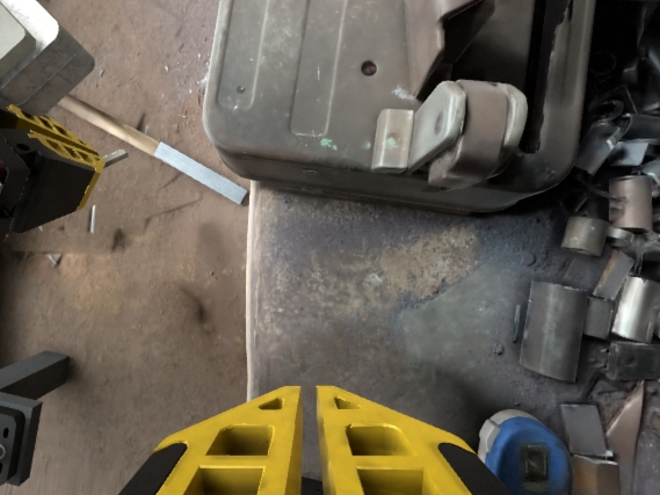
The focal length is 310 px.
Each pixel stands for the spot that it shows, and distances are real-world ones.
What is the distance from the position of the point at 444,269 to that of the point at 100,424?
1.750 feet

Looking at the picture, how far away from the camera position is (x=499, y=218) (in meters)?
0.31

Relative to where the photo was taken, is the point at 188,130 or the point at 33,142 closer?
the point at 33,142

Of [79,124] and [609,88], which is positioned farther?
[79,124]

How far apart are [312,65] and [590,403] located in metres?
0.37

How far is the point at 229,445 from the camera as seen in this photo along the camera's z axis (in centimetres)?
6.7

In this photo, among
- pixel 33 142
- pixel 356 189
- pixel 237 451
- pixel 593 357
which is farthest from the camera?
pixel 593 357

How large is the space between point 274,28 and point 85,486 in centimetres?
65.1

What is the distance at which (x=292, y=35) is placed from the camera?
0.22 metres

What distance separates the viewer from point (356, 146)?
22.5cm

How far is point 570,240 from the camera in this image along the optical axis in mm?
292

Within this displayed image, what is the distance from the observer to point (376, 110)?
0.735ft

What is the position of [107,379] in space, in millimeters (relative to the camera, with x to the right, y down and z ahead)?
(-339, 197, 447)

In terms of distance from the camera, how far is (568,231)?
29.5 centimetres

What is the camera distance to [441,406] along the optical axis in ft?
1.02

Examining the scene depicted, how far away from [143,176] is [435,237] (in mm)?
409

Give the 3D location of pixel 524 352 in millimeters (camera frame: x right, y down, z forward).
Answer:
(156, 84, 293)
